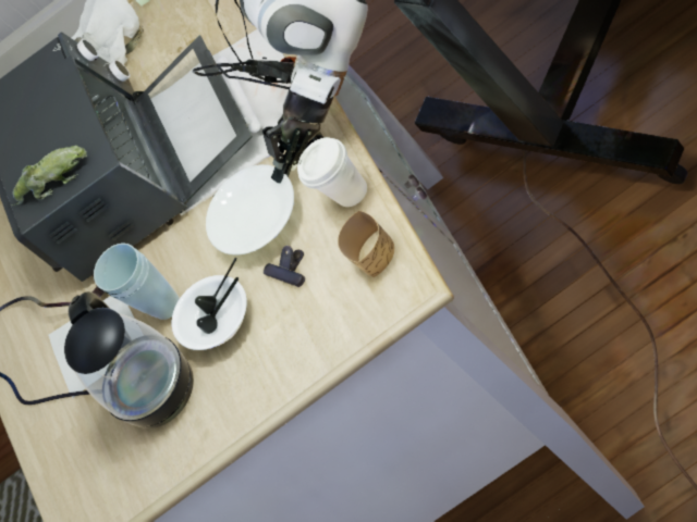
- Tell me if the stacked blue-green plastic cups @ (158, 288) is nearer to the camera than 9 m.
- yes
- Find the difference in distance from the camera, pixel (599, 388) versus the glass electric kettle @ (138, 374). Give it in m. A rough figure will do.
- 0.8 m
- In terms of distance to the camera, which is greater: the black clip @ (289, 263) or pixel (527, 486)?
- pixel (527, 486)
- Is distance camera to the white plate @ (263, 200) smaller than 6 m?
- yes
- How distant is the glass electric kettle @ (138, 374) from the white plate @ (263, 200)? Give it in m. A rough figure will do.
- 0.4 m
- what depth is pixel (163, 198) at
Give it in m. A rough figure will do.
- 4.4 m
- How far is pixel (23, 137) from where the picture was taken? Give it in m. A rough figure will do.
- 4.4 m
